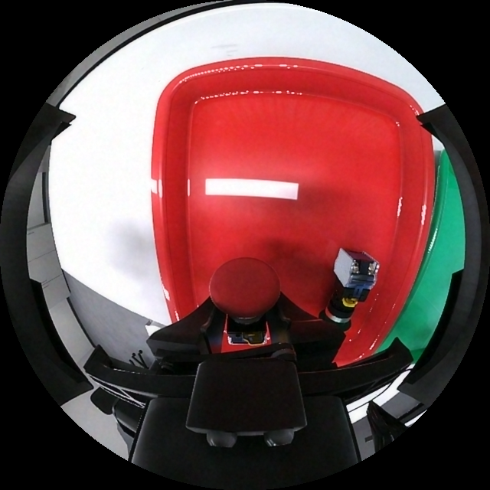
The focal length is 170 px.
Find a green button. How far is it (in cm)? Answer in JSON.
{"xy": [346, 292], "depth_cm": 11.7}
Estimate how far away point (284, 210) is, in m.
0.141
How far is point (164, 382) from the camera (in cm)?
3.5
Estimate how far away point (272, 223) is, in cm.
14.7
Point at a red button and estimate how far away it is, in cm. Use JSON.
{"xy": [234, 282], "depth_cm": 8.4}
